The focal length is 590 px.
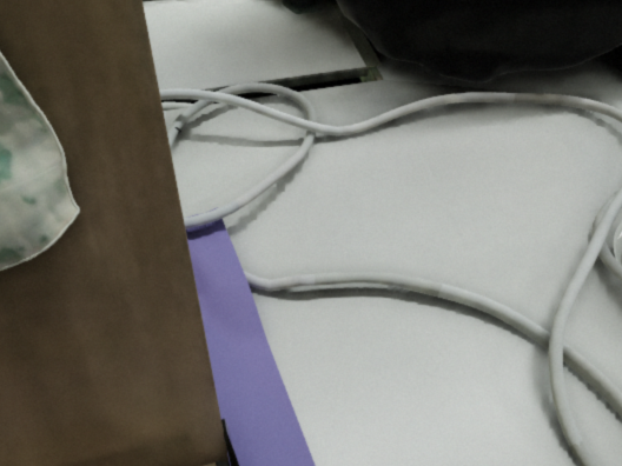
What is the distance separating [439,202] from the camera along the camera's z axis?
0.437 m

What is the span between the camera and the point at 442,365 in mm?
355

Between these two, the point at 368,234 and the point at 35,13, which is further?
the point at 368,234

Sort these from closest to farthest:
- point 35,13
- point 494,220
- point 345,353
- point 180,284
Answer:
1. point 35,13
2. point 180,284
3. point 345,353
4. point 494,220

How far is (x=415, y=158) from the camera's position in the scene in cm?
46.5

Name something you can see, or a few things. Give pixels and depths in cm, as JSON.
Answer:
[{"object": "white cable", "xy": [581, 271], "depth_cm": 36.6}]

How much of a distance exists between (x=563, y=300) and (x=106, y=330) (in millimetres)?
262

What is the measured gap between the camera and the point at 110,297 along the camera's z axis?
0.730ft

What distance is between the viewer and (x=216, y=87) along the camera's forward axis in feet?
1.650

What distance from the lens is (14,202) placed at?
18.5cm

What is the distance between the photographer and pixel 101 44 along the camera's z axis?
18.0 cm

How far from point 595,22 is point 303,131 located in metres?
0.263

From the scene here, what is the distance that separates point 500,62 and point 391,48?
0.091 m

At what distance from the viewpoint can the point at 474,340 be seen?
367 millimetres

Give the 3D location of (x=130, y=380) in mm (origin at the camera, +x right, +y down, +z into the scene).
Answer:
(-77, 63, 244)

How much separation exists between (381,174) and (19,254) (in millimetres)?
304

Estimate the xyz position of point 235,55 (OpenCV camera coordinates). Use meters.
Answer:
(-0.070, -0.162, 0.532)

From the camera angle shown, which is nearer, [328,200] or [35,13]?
[35,13]
